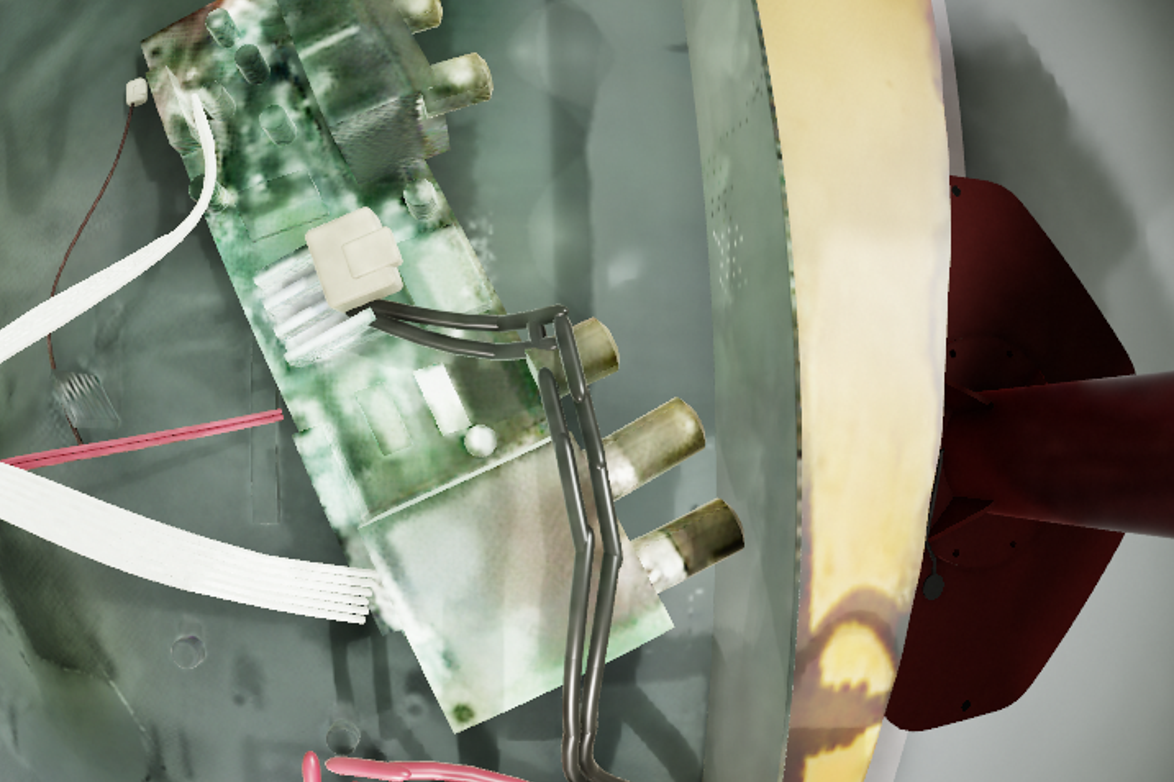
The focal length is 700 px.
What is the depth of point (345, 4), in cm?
9.5
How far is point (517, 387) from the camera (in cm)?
11.7
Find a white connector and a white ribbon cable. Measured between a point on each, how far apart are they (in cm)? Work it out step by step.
White connector: at (373, 251), depth ≈ 10.3 cm
White ribbon cable: at (118, 541), depth ≈ 7.4 cm
Gap across the image ≈ 4.8 cm
Depth gap = 10.3 - 7.4 = 2.9 cm
Distance = √(gap across the image² + depth gap²) = √(4.8² + 2.9²) = 5.6 cm
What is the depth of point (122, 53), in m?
0.12
